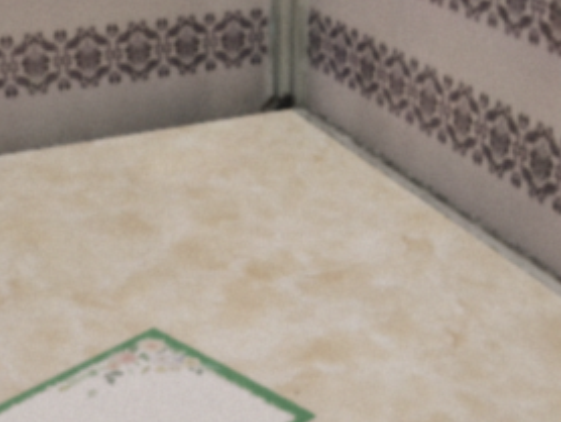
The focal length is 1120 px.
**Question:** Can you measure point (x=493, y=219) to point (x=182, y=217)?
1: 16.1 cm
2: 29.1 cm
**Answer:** 2

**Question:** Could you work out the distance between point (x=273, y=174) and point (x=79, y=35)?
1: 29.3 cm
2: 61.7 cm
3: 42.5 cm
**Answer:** 1

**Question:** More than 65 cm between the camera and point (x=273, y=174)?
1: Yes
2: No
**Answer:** 1

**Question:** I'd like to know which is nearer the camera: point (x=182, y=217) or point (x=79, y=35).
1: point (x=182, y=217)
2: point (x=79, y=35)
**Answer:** 1

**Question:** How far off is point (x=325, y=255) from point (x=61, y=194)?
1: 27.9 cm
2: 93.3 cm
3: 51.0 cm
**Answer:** 1

